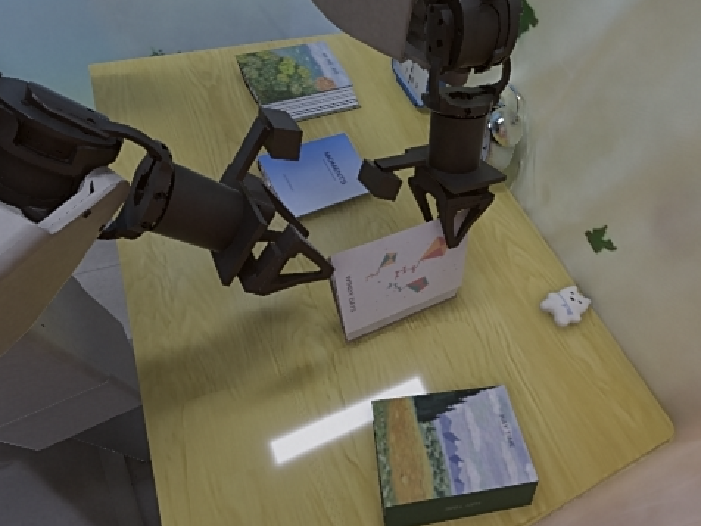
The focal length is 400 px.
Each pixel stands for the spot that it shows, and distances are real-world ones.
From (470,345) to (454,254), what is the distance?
13.3 centimetres

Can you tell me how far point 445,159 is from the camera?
0.409 m

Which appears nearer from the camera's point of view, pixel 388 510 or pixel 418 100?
pixel 388 510

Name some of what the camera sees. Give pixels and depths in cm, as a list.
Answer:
- green photo album (308, 95): 79.4 cm
- hay time book (471, 428): 43.4 cm
- small white plush bear (572, 304): 53.8 cm

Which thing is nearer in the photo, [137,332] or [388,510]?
[388,510]

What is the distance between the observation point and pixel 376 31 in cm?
38.7

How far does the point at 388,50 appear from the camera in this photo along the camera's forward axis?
39.4 centimetres

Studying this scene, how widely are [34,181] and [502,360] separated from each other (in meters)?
0.491

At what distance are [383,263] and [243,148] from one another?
183 millimetres

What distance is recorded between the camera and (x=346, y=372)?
506 millimetres

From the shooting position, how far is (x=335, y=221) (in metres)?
0.652

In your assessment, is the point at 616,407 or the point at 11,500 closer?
the point at 616,407

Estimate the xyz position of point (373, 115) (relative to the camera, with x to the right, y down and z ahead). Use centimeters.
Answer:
(5.6, -27.5, 80.6)

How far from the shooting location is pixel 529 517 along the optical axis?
0.396 meters

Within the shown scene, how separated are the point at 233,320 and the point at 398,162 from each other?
304 mm

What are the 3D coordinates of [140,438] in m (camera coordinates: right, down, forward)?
(-0.395, 0.345, 0.811)

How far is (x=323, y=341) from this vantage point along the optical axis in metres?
0.533

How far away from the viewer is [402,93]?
849mm
